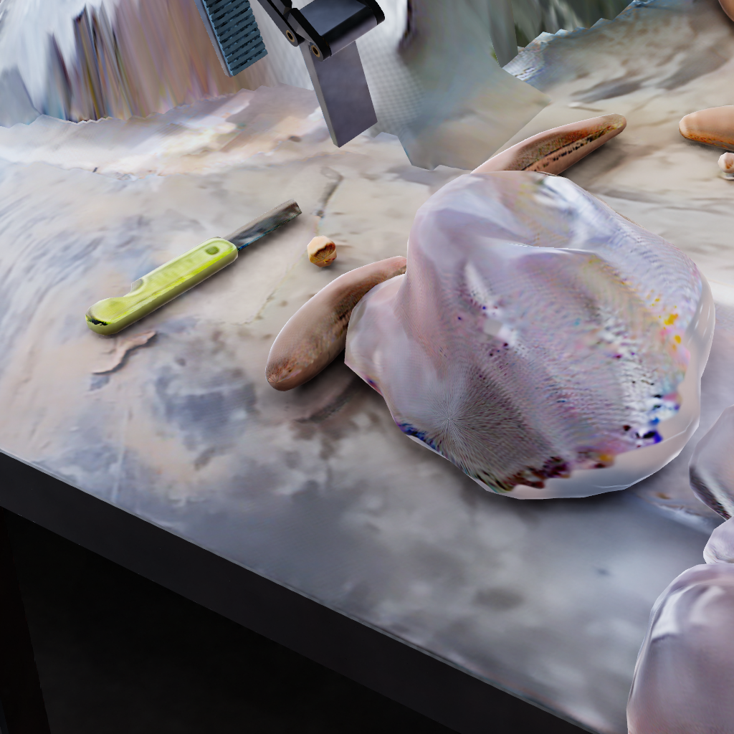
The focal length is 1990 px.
The surface at 3,580 vs the small green handled knife seen at 216,257, which is nearer the lens?
a: the surface at 3,580
b: the small green handled knife seen at 216,257
b

Depth order question: does the surface at 205,639 come after the sweet potato seen at 320,336 going away from the camera?
a: Yes
b: No
a

quick q: the surface at 26,559 farther from cam than the surface at 565,28?
a: No
b: Yes
b

Going by depth from the camera, is the surface at 692,469 the nearer one relative to the surface at 345,696?
a: Yes
b: No
a

Depth reading at the surface at 466,40?
a: 7.0 ft
b: 3.9 ft
c: 12.6 ft
b

